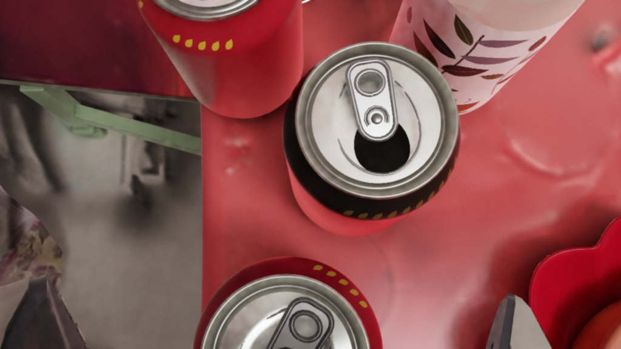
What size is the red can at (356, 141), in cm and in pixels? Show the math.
True span ≈ 6.9 cm
Opposite edges: (291, 183), (449, 84)
Apparent span = √((449 − 291)² + (183 − 84)²) = 186 px
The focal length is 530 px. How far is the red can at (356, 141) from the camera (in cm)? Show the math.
Depth = focal length × true span ÷ apparent span = 530 × 6.9 ÷ 186 = 19.7 cm
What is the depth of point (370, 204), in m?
0.188
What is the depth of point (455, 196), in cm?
29.4
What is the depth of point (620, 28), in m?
0.312
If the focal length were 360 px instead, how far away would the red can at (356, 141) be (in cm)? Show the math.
Depth = focal length × true span ÷ apparent span = 360 × 6.9 ÷ 186 = 13.4 cm
